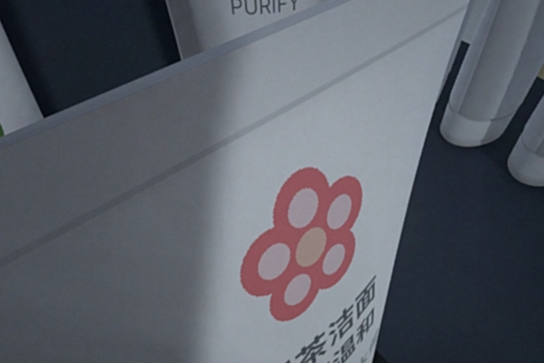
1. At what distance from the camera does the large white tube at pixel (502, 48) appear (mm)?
Maybe 204 millimetres.
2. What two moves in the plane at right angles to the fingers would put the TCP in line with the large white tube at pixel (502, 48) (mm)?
Approximately 114 millimetres right and 73 millimetres up.
